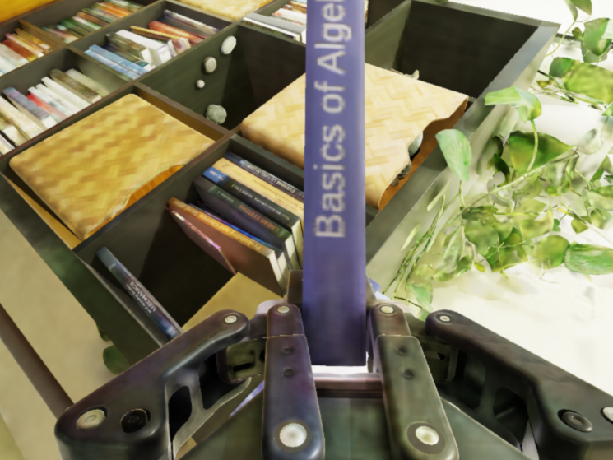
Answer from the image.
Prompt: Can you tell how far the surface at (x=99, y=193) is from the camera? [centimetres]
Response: Around 60.4 cm.

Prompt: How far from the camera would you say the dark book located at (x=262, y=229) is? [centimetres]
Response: Around 56.8 cm.

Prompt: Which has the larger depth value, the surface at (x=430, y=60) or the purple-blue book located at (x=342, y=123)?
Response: The surface at (x=430, y=60).

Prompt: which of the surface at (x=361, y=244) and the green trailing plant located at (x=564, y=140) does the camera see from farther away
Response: The green trailing plant located at (x=564, y=140).

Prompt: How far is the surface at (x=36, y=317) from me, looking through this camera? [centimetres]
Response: Around 92.3 cm.

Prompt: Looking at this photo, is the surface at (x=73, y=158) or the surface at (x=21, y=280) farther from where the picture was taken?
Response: The surface at (x=21, y=280).

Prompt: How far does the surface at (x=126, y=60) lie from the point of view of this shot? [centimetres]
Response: Around 93.0 cm.

